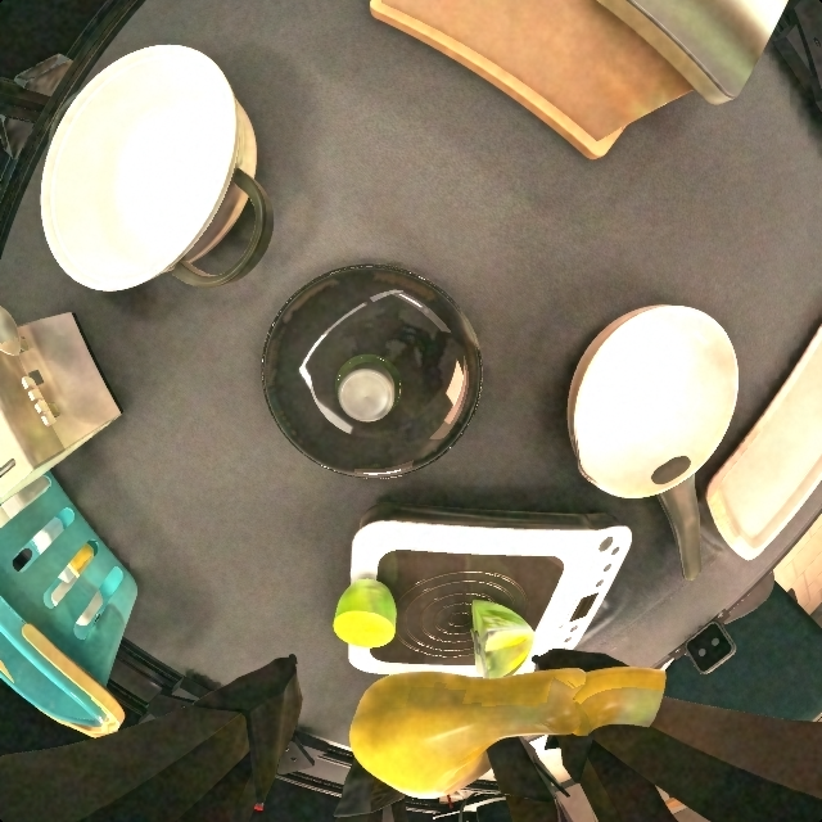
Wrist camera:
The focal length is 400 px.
[request] Jaw opening for the black pot lid? Give it in mm. Don't use digits.
[reply] one hundred twelve millimetres
[request] Camera-wise, the white pan or the black pot lid, which is closer?
[reply] the black pot lid
[request] Find the distance between the white pot @ 147,190 and the camera. Give it in mm. Don't use digits.
[reply] one hundred sixty-five millimetres
